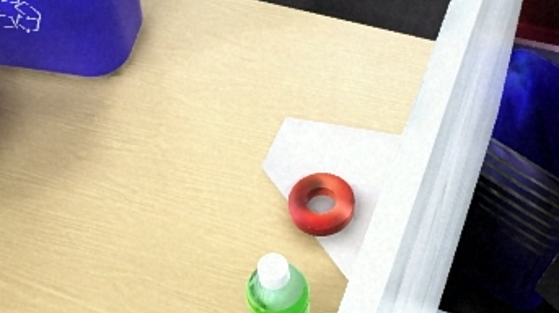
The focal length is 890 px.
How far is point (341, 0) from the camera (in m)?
2.316
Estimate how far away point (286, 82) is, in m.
1.257
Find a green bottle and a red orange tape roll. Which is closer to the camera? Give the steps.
Green bottle: pixel (274, 282), depth ≈ 88.4 cm
Red orange tape roll: pixel (343, 198), depth ≈ 113.7 cm
Comparison: 88.4 < 113.7
Closer to the camera: green bottle
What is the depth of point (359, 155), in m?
1.189
